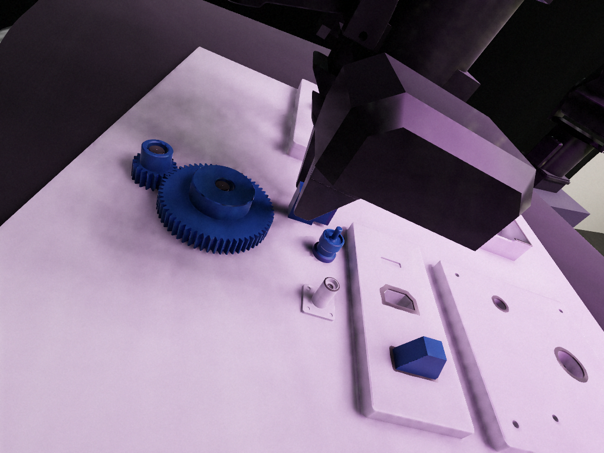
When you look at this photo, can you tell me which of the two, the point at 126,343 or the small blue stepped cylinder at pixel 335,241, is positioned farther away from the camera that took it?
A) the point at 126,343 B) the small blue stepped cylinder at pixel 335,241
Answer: B
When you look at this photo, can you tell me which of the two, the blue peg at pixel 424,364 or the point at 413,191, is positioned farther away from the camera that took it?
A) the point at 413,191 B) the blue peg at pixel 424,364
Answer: B
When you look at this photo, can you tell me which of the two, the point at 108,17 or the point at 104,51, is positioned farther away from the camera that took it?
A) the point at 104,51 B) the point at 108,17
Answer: B
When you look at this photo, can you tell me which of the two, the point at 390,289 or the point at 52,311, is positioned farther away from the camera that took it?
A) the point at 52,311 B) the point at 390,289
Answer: B
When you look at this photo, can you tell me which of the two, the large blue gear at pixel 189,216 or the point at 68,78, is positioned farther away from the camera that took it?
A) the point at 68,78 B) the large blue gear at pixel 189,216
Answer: A
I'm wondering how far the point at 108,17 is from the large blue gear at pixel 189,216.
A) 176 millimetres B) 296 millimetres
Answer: B
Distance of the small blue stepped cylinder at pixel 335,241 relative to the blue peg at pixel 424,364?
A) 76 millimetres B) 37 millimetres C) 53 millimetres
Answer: A
